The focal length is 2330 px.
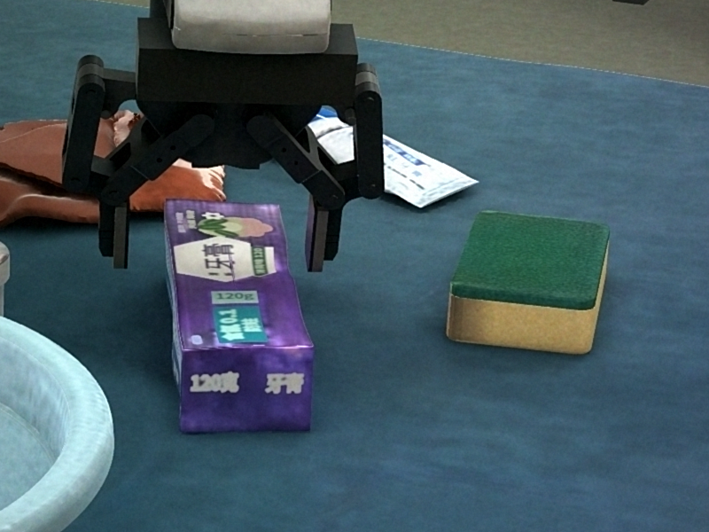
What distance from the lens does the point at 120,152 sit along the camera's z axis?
1.078 m

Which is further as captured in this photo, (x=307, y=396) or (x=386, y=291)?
(x=386, y=291)

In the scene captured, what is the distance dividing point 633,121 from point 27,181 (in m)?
0.401

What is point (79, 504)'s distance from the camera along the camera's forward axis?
732 mm

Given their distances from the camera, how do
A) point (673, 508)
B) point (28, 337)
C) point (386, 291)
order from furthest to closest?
point (386, 291) > point (673, 508) > point (28, 337)

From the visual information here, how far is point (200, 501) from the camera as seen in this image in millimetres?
933

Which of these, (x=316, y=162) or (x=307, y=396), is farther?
(x=316, y=162)

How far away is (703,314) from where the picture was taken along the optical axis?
1.149 m

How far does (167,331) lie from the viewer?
3.600ft

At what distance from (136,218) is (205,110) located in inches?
8.29

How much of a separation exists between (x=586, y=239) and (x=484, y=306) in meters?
0.092

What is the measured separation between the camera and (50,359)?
822 mm

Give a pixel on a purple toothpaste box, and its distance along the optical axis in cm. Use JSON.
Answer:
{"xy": [241, 269], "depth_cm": 106.5}

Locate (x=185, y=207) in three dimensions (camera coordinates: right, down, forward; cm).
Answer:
(-8.2, -2.8, 113.9)

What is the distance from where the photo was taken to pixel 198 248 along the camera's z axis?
1.087 meters

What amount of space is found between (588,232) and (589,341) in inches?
3.62

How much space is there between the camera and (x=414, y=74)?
1.525 m

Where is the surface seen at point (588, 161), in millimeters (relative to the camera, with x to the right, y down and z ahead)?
(138, -61, 1368)
